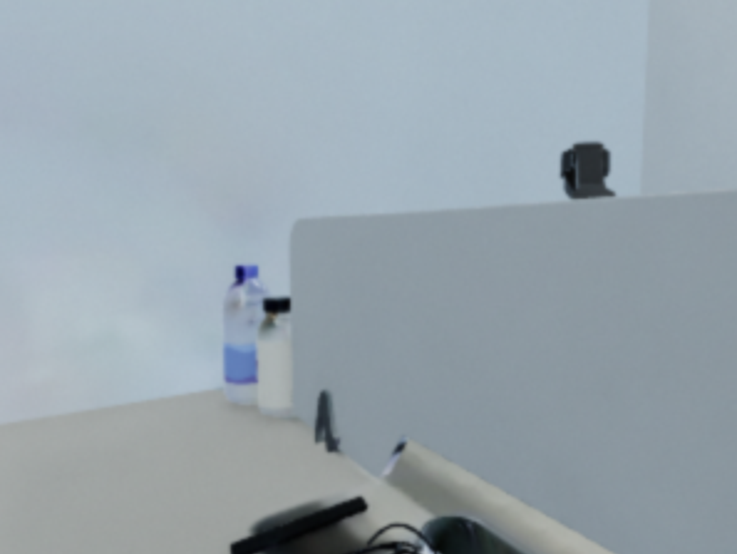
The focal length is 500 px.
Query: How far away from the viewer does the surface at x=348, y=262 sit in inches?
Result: 20.0 in
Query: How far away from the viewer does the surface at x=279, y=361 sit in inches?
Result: 26.0 in
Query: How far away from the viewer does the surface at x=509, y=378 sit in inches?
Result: 12.6 in
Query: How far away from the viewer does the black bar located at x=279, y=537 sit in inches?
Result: 15.6 in
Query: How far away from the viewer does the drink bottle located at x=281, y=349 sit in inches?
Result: 26.0 in
